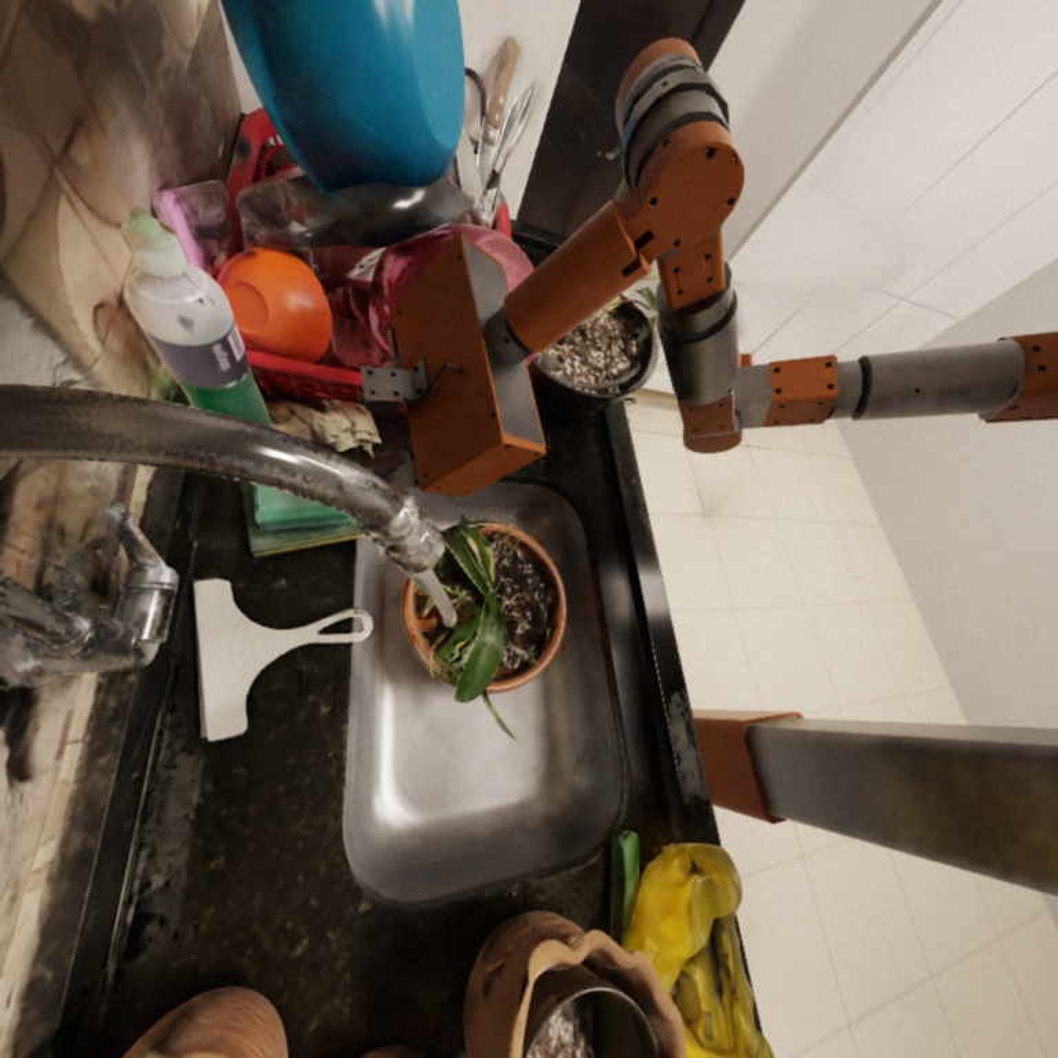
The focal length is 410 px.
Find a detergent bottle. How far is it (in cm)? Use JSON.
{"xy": [179, 305], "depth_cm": 28.5}
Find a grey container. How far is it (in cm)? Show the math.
Position in the image: (368, 215)
Edges: (253, 213), (474, 198)
Apparent size = √((474 − 253)² + (213 − 198)²) = 222 px
True size ≈ 23.5 cm
Distance = focal length × true size ÷ apparent size = 410 × 23.5 ÷ 222 = 43.4 cm
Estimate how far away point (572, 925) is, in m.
0.352
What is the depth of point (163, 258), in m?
0.263
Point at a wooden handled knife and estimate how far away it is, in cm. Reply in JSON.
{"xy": [495, 119], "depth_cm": 59.4}
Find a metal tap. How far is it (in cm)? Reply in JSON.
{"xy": [113, 418], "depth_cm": 9.4}
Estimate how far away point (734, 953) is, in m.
0.403
